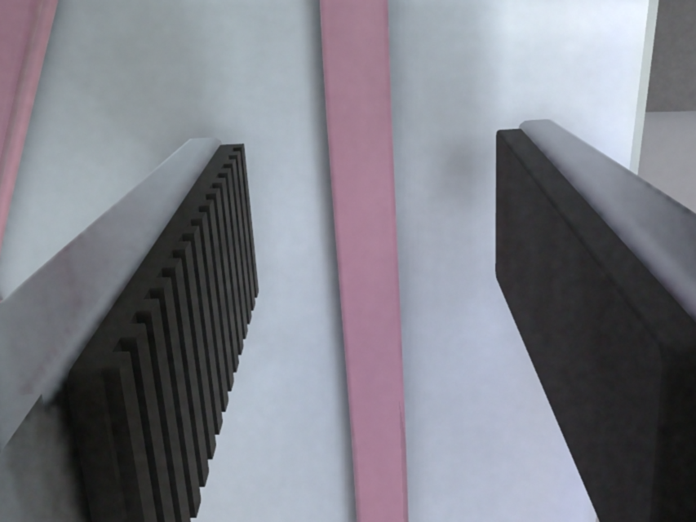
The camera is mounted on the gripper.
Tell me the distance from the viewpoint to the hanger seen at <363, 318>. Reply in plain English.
135 millimetres.
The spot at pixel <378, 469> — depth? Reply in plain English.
Approximately 146 millimetres.
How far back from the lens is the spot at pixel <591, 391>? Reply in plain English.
I'd estimate 66 millimetres.
